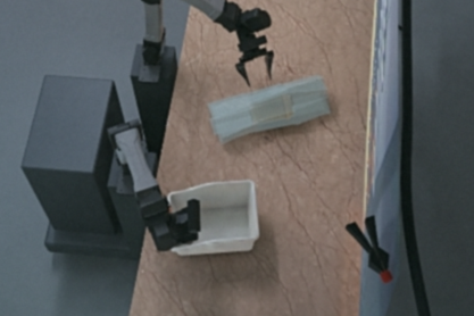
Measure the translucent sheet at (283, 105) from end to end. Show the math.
Real size ≈ 39.8 cm
Opposite edges: (211, 124), (327, 94)
Size in pixels = √((327 - 211)² + (124 - 94)²) = 120 px
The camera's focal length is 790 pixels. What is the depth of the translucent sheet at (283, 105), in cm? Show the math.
Depth = focal length × real size / size in pixels = 790 × 39.8 / 120 = 262.0 cm
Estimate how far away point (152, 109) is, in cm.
295.8
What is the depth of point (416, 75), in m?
3.627
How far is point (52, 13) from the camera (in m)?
3.857
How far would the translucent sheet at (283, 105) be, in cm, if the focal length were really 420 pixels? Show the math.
Depth = focal length × real size / size in pixels = 420 × 39.8 / 120 = 139.3 cm
